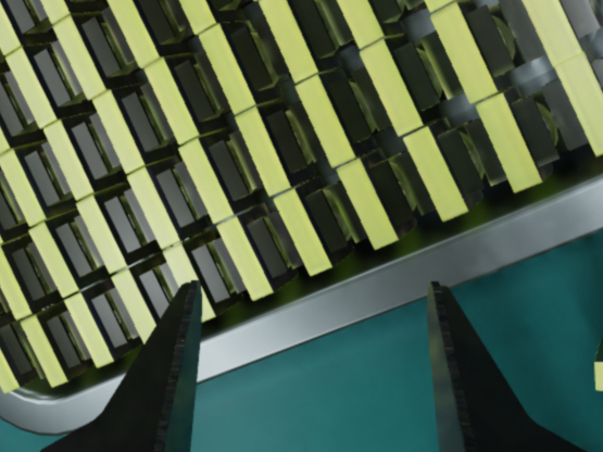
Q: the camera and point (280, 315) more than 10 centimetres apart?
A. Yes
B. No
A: A.
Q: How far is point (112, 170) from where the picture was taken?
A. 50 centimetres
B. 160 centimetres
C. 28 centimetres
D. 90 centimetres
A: C.
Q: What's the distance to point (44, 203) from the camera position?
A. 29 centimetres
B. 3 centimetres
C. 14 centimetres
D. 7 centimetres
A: A.
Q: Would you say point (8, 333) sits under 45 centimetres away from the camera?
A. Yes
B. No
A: A.
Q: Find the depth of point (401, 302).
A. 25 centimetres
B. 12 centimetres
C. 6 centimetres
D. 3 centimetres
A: A.
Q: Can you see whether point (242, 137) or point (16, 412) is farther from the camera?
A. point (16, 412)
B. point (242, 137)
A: A.
